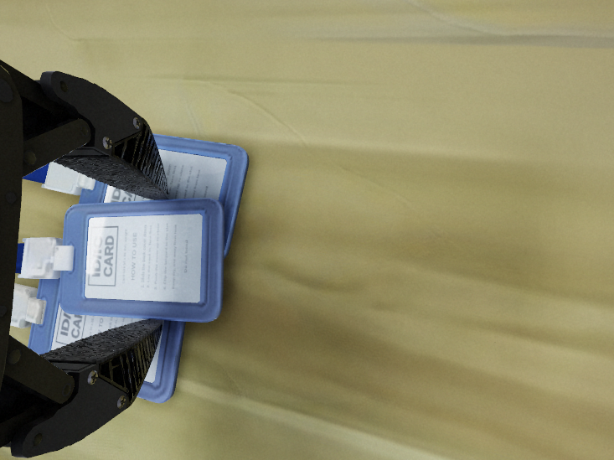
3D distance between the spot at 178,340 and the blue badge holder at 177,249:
5.2 centimeters
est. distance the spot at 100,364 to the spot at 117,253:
8.9 centimeters
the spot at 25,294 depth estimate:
18.7 centimeters
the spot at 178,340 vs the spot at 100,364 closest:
the spot at 100,364
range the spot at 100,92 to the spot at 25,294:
16.7 centimeters
